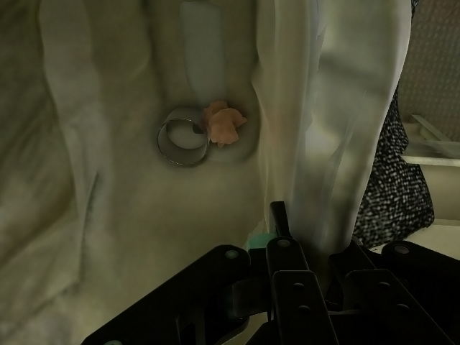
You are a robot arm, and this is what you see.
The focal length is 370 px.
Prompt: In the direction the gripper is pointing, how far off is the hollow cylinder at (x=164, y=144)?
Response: 23.7 centimetres.

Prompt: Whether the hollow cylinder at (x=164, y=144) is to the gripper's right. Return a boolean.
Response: False

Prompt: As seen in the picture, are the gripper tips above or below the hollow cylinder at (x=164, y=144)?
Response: Below.

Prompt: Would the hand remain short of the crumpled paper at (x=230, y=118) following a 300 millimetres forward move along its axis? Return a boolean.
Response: False

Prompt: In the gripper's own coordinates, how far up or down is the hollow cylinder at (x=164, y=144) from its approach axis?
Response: Down: 2.4 centimetres.

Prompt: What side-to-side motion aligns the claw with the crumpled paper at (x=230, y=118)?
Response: Left: 1.9 centimetres.

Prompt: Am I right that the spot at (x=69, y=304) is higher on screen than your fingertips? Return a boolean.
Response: False.

